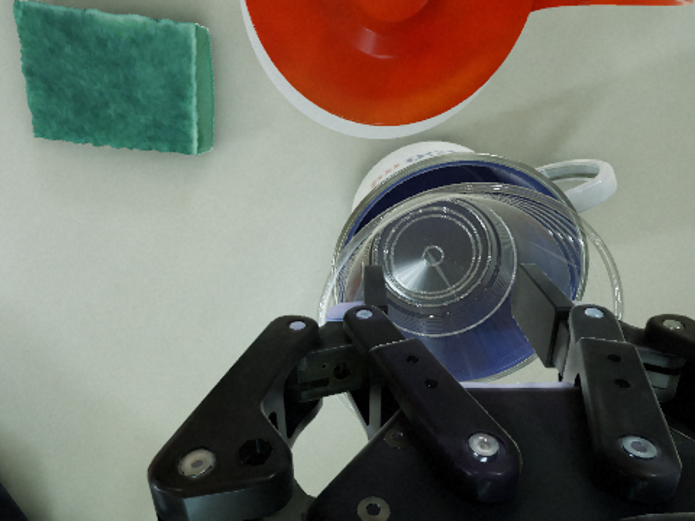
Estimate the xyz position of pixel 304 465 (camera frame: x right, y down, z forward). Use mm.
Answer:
(-31, 150, 323)

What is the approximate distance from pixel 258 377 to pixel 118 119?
0.582 feet

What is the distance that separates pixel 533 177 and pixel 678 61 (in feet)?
0.454

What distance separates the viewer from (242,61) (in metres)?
0.225

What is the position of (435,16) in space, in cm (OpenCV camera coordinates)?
(1.2, -3.4, 6.1)

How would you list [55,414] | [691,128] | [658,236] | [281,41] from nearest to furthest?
[281,41] → [691,128] → [658,236] → [55,414]

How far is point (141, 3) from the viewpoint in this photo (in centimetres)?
21.7

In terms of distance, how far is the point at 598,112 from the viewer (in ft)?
0.744

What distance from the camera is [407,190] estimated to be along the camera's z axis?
0.243 metres

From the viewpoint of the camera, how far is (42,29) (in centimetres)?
20.4

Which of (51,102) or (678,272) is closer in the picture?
(51,102)

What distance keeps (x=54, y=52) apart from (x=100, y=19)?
0.028 m

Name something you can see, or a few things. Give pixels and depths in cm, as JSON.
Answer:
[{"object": "green sponge", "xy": [112, 91], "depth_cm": 21.3}]

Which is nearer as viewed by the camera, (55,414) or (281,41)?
(281,41)

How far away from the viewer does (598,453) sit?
73 mm

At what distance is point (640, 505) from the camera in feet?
0.225

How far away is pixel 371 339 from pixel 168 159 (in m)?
0.185

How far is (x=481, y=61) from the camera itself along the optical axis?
0.211 ft
